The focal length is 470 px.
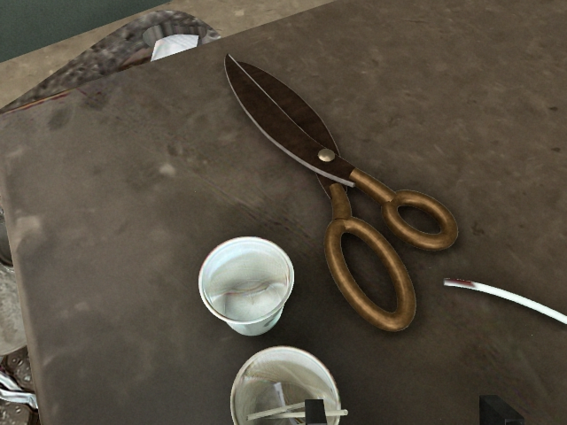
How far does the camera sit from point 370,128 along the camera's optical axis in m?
0.38

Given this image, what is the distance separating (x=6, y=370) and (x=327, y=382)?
987 mm

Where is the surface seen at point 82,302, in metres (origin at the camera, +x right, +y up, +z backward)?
(-0.131, -0.059, -0.306)

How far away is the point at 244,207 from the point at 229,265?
6.5 centimetres

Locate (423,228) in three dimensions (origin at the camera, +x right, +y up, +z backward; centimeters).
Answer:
(9.7, -1.1, -32.7)

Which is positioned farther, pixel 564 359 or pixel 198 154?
pixel 198 154

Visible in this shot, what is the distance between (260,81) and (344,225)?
0.16 m

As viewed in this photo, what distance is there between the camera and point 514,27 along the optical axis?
0.43 metres

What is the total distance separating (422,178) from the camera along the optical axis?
1.145ft

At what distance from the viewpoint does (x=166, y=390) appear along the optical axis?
276 mm

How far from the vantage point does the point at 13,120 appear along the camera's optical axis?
1.290 ft

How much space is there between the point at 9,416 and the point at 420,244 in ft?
3.24

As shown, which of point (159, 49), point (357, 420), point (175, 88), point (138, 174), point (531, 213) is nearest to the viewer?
point (357, 420)

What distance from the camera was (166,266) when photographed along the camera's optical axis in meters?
0.32

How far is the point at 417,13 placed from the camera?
450 mm

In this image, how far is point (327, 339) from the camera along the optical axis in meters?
0.29

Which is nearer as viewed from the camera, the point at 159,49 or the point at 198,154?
the point at 198,154
